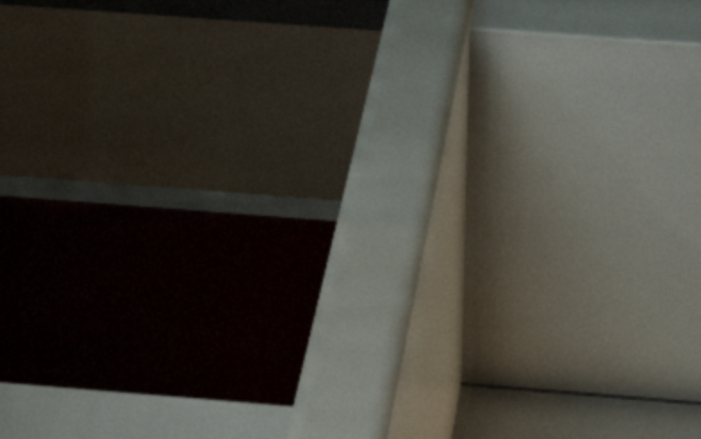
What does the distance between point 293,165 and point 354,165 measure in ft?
1.856

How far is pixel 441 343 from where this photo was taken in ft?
1.529

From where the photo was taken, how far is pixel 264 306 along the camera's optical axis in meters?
0.776

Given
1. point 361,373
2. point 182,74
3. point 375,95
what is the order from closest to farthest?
point 361,373 < point 375,95 < point 182,74

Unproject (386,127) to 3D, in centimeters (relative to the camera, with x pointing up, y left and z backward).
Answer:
(1.3, -0.5, -44.5)

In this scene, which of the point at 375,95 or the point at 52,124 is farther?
the point at 52,124

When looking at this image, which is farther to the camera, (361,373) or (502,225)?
(502,225)

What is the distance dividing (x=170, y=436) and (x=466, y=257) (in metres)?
0.085

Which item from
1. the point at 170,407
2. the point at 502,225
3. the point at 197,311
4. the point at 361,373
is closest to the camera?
the point at 361,373

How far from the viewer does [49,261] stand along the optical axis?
790 millimetres

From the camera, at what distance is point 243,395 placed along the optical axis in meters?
0.747

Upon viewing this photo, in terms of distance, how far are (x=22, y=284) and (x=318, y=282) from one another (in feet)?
0.234

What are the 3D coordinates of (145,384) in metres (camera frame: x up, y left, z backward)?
(-0.038, 0.047, -0.751)

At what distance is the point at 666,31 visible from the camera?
0.473m

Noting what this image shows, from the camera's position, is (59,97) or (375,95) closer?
(375,95)

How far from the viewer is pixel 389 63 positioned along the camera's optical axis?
1.505 feet

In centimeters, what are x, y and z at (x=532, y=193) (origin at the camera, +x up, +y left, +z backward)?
(0.4, -2.7, -48.9)

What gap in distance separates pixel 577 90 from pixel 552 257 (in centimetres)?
3.1

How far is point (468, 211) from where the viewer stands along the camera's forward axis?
1.617ft

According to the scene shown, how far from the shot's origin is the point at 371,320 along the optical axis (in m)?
0.409

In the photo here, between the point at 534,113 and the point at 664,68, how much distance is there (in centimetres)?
2.1

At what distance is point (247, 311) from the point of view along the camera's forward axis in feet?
2.539

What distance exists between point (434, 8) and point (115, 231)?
339 millimetres
